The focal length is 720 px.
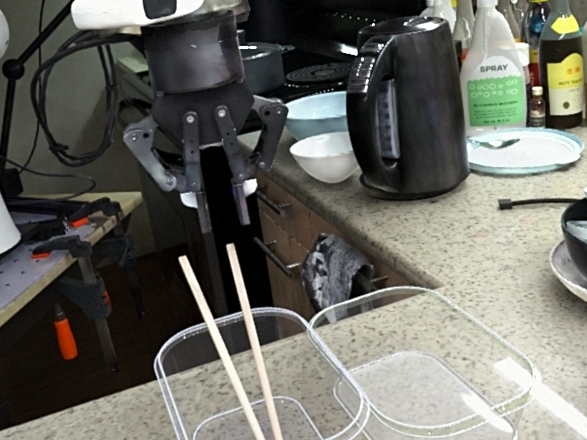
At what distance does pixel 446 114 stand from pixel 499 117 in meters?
0.275

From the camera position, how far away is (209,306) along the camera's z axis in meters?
1.637

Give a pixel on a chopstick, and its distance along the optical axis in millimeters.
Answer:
(233, 260), 649 millimeters

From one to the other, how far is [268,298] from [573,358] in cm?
104.8

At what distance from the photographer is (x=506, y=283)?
0.771 metres

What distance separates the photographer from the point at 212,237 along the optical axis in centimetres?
153.8

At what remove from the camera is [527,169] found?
1043mm

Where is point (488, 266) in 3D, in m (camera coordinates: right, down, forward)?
(0.217, 0.051, 0.811)

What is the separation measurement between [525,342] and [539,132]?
0.607 m

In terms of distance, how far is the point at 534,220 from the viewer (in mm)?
904

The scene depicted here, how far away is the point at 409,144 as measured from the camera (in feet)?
3.199

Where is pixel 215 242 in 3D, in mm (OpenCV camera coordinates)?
(-168, 47, 1549)

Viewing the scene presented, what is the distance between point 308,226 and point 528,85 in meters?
0.454

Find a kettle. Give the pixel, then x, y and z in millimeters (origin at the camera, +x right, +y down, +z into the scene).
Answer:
(408,117), at (154, -138, 962)

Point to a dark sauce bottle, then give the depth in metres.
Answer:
(559, 75), 1.177 metres

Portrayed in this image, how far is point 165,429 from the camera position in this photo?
2.045 ft

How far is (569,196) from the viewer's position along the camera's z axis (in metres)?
0.957
